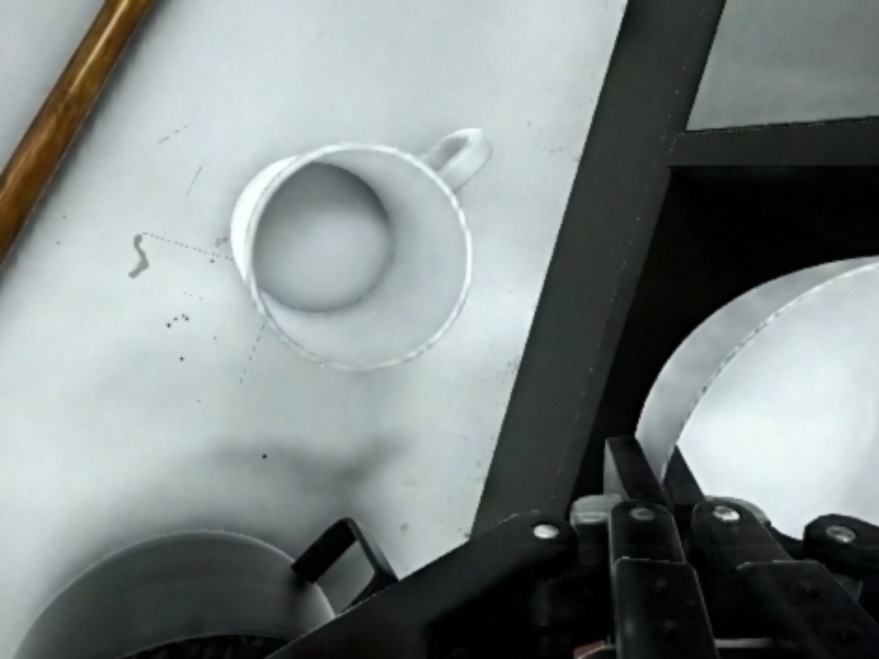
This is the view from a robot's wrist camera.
**Question:** Before I do anything, I need to know how wide the white cup seen at x=334, y=229 is.
A: 13.4 centimeters
B: 3.7 centimeters
C: 7.0 centimeters
**Answer:** C: 7.0 centimeters

**Question:** Looking at this photo, what's the depth of the black container seen at x=107, y=598?
A: 22.6 centimeters
B: 15.9 centimeters
C: 11.2 centimeters
**Answer:** A: 22.6 centimeters

**Question:** Which has the larger depth value, the white cup seen at x=334, y=229 or the brown wooden spoon seen at x=97, y=64?
A: the brown wooden spoon
B: the white cup
**Answer:** B: the white cup

